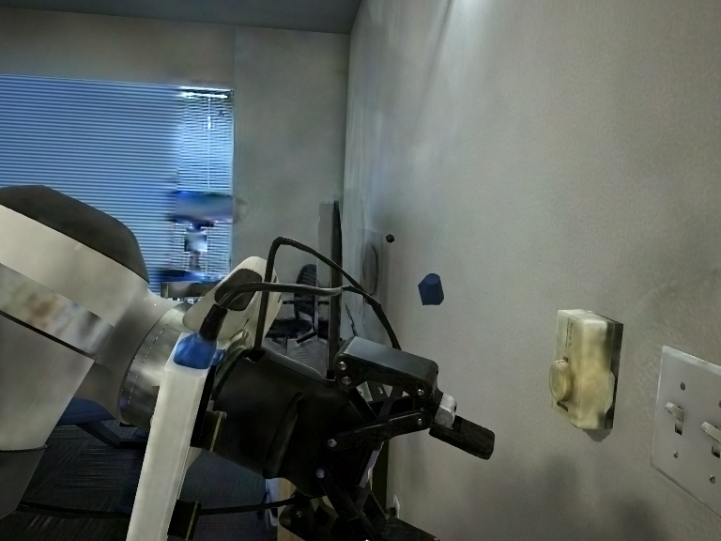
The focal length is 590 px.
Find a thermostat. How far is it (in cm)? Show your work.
Pixel: (597, 366)
Endpoints: (580, 429), (591, 310)
Size in the image = sqrt((591 - 580)^2 + (429 - 310)^2) = 120 px
Real size ≈ 12.5 cm
Distance = focal length * real size / size in the image = 590 * 12.5 / 120 = 61.5 cm
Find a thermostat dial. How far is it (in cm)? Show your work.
Pixel: (556, 372)
Endpoints: (561, 359), (561, 401)
Size in the image = 401 - 359 = 42 px
Real size ≈ 4.4 cm
Distance = focal length * real size / size in the image = 590 * 4.4 / 42 = 61.8 cm
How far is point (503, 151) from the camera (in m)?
0.968
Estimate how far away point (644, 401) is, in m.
0.562
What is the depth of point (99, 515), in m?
0.355
